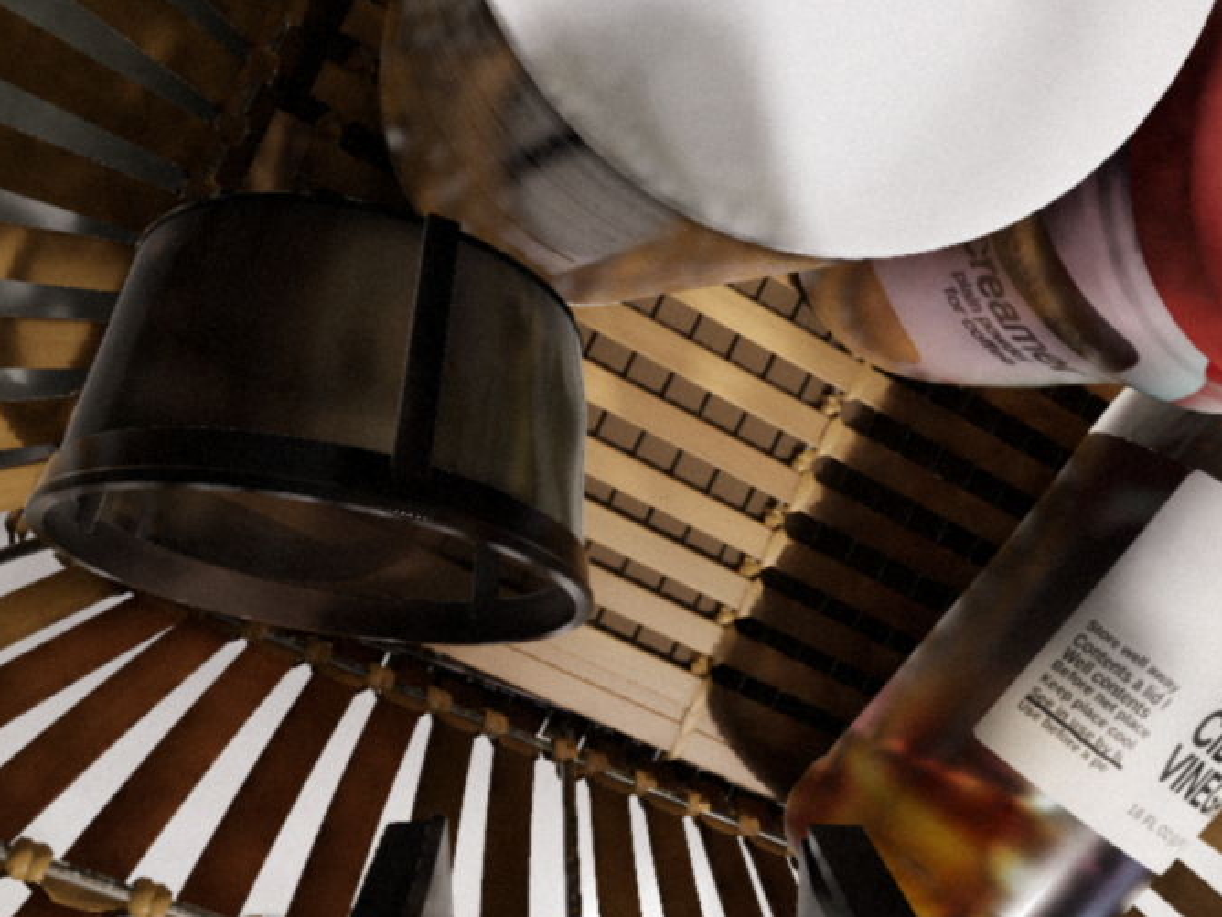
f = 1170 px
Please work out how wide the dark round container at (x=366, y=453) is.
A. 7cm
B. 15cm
A. 7cm

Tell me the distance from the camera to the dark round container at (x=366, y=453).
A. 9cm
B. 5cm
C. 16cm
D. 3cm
C. 16cm

